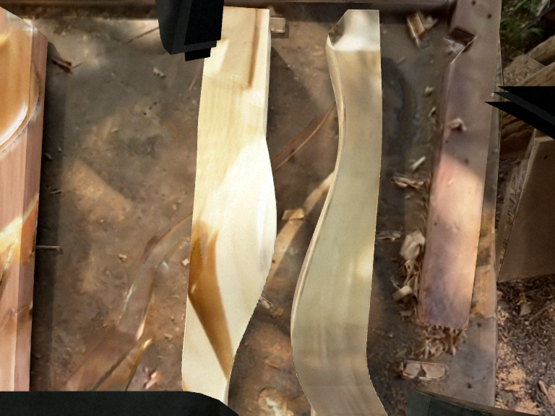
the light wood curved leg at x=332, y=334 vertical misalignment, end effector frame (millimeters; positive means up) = -72
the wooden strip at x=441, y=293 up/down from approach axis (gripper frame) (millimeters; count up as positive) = -75
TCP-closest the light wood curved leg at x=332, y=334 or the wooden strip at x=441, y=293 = light wood curved leg
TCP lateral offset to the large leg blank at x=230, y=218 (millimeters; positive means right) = -39
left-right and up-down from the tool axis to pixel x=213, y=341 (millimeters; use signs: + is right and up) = (-54, -90)
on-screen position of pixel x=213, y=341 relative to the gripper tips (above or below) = above
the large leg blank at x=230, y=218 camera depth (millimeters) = 267
